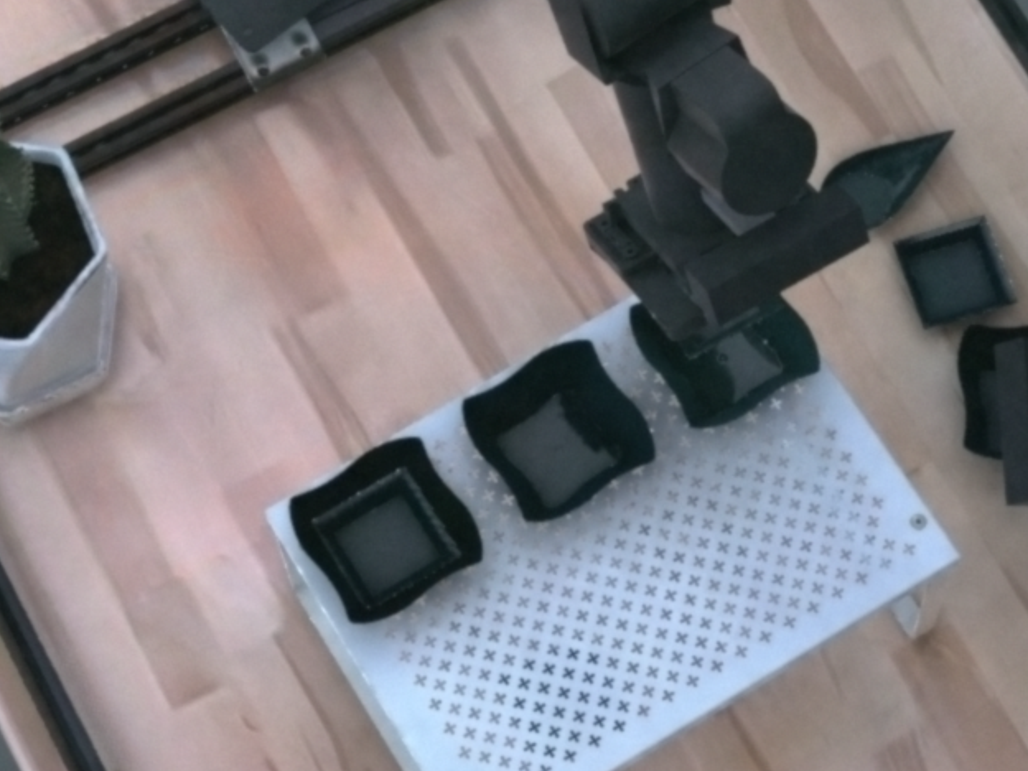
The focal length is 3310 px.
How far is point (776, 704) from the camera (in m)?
1.975
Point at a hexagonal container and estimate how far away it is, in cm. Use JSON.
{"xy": [5, 419], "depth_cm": 202.1}
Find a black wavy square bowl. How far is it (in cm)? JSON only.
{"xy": [572, 455], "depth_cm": 186.9}
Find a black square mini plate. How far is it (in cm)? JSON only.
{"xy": [957, 271], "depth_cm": 206.8}
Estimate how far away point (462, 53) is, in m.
2.133
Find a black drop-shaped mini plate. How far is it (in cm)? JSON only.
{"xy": [892, 183], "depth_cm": 209.2}
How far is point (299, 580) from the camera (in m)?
1.991
